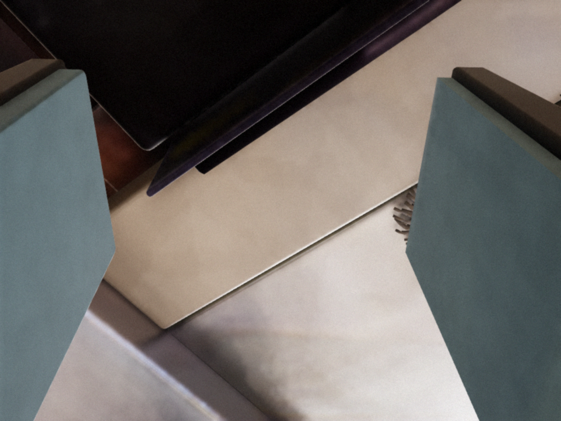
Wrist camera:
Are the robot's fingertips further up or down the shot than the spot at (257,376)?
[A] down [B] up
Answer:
B
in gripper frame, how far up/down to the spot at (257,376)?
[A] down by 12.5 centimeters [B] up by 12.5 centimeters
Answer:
A
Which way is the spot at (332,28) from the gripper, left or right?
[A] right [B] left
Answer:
A
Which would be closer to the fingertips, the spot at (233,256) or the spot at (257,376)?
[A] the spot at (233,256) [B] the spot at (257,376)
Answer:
A
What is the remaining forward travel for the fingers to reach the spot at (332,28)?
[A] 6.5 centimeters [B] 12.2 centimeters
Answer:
A
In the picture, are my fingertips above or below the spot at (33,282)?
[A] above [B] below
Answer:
A
